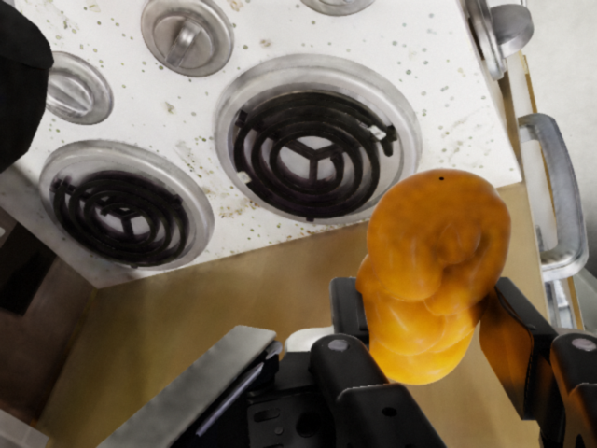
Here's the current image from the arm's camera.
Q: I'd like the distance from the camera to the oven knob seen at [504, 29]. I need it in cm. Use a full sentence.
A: Relative to the camera, the oven knob seen at [504, 29] sits at a depth of 35.8 cm.
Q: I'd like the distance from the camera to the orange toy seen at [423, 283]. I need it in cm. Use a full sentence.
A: Relative to the camera, the orange toy seen at [423, 283] sits at a depth of 14.0 cm.
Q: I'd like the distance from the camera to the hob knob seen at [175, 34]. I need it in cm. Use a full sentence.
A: Relative to the camera, the hob knob seen at [175, 34] sits at a depth of 32.9 cm.
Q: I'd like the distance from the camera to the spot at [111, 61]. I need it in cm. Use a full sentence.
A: Relative to the camera, the spot at [111, 61] sits at a depth of 36.2 cm.
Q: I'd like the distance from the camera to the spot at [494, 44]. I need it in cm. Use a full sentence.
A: Relative to the camera, the spot at [494, 44] sits at a depth of 34.9 cm.
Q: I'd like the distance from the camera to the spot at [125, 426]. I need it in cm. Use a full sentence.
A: Relative to the camera, the spot at [125, 426] sits at a depth of 9.1 cm.
